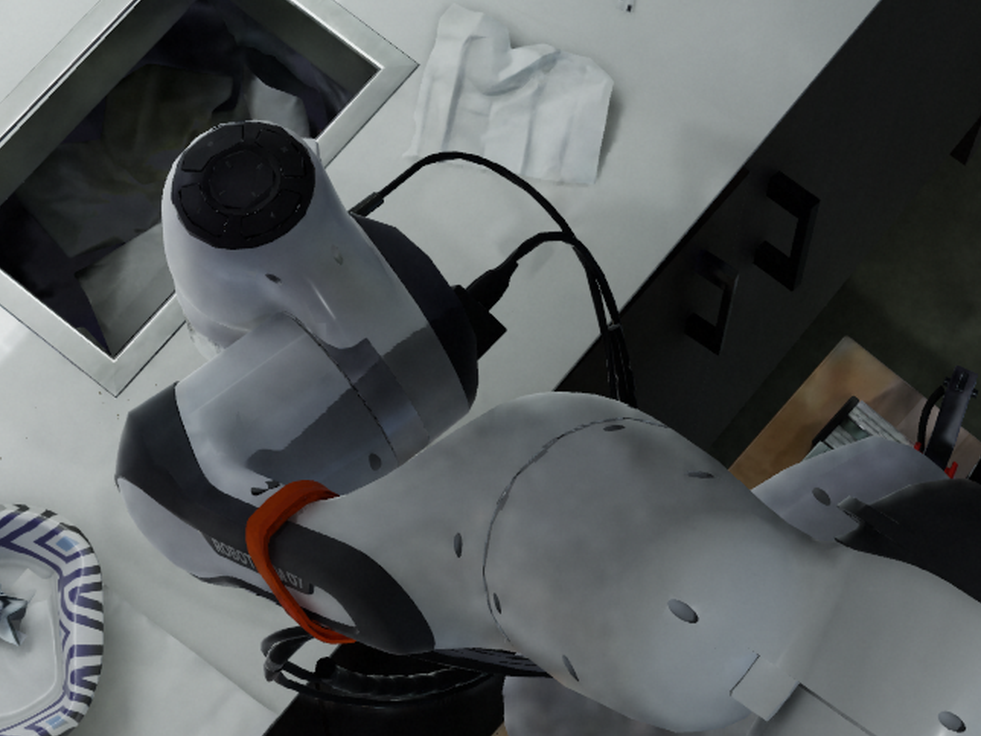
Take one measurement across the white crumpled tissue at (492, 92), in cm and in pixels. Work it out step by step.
Real size ≈ 12.0 cm
Opposite edges: (422, 79), (607, 113)
Size in the image = √((607 - 422)² + (113 - 79)²) = 188 px
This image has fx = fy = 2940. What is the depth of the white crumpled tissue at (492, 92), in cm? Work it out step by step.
Depth = focal length × real size / size in the image = 2940 × 12.0 / 188 = 187.7 cm
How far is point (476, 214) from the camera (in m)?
1.84
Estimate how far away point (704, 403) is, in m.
2.40
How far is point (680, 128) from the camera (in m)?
1.87
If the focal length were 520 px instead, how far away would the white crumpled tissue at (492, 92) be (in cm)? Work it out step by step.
Depth = focal length × real size / size in the image = 520 × 12.0 / 188 = 33.2 cm
